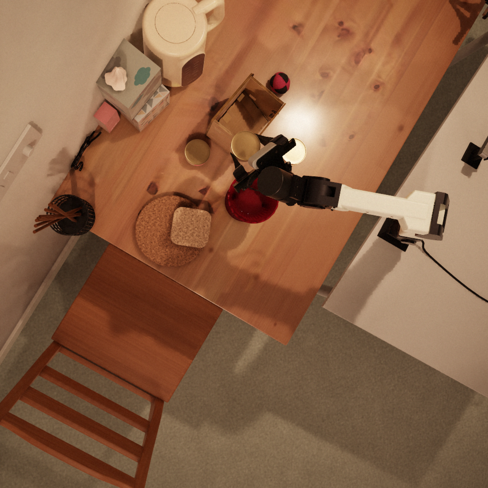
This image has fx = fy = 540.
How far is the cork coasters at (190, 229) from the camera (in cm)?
142.1
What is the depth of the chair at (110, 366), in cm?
172.5
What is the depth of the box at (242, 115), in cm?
129.4
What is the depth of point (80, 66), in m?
1.021
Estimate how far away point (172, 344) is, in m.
1.751
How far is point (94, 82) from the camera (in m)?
1.168
